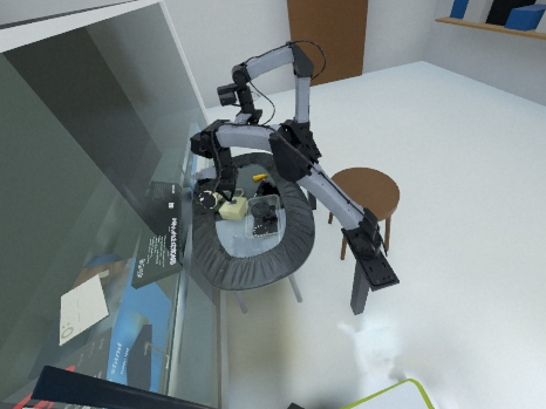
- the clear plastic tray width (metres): 0.135
